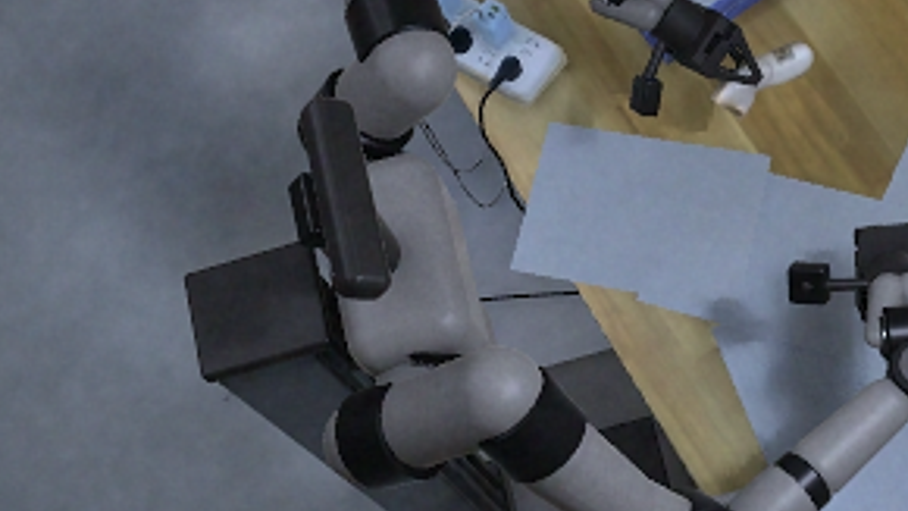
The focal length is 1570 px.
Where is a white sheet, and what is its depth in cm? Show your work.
Pixel: (583, 208)
Opposite edges: (529, 194), (754, 233)
Apparent size = sqrt((754 - 529)**2 + (233 - 194)**2) = 228 px
Physical size ~ 29.6 cm
Distance = focal length * physical size / apparent size = 1570 * 29.6 / 228 = 203.8 cm
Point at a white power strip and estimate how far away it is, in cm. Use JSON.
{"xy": [480, 57], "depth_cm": 206.8}
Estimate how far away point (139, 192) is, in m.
2.936
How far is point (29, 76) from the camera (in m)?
3.037
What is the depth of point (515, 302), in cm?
276.4
